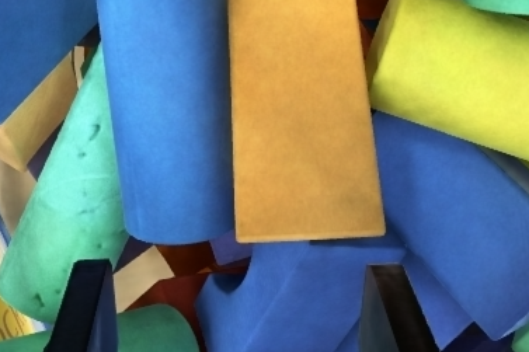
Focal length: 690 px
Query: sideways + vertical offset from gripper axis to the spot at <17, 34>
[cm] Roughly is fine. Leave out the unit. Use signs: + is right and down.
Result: (-7, -2)
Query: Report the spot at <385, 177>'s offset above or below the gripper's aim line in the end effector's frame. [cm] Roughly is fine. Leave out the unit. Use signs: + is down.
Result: 3
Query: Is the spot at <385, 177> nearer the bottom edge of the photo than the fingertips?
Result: nope
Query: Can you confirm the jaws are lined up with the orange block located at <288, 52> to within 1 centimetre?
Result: nope
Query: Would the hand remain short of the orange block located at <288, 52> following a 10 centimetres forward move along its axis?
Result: nope
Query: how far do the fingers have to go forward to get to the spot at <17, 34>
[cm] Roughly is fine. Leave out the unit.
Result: 10
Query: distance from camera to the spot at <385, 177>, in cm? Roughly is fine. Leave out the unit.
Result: 23
